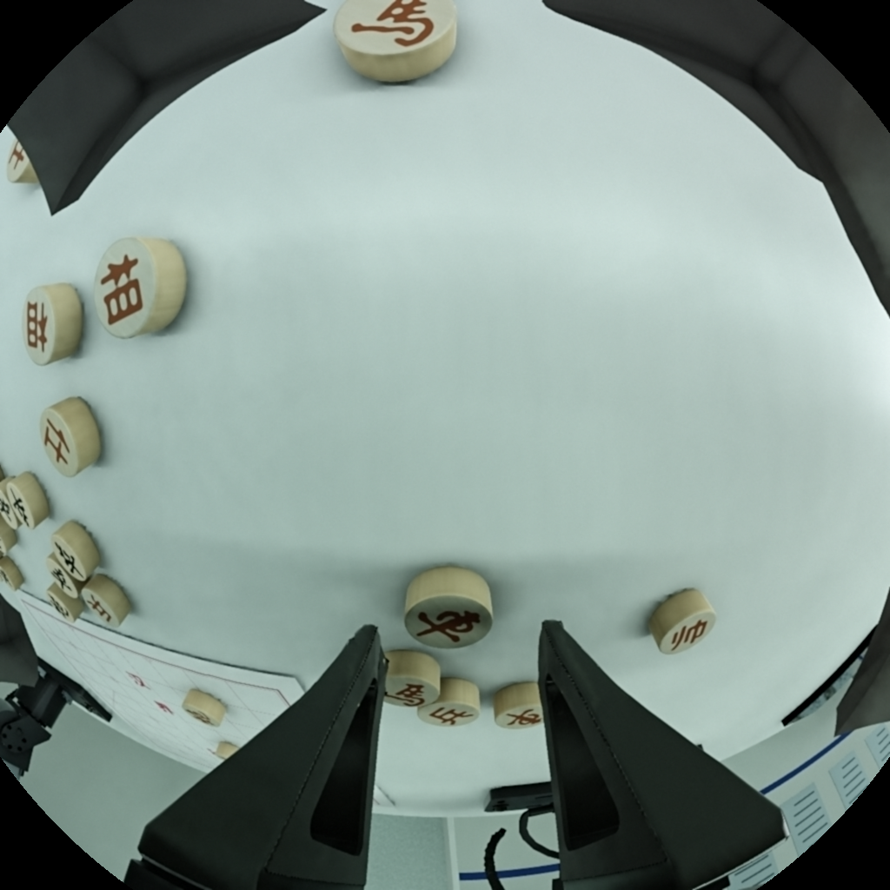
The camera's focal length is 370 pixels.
Question: Quick sanity check: is point (370, 129) closer than 0.2 meters to the end effector tips?
[1] No [2] Yes
Answer: [2]

Question: Up-down offset from the TCP line to point (456, 188), per the wrist camera?
[1] 0.11 meters up [2] 0.11 meters down
Answer: [1]

Question: What planar nudge makes the fingers point straight at point (629, 216)?
[1] 0.04 meters to the right and 0.10 meters up [2] 0.04 meters to the left and 0.10 meters down [3] 0.04 meters to the left and 0.10 meters up [4] 0.04 meters to the right and 0.10 meters down
Answer: [1]

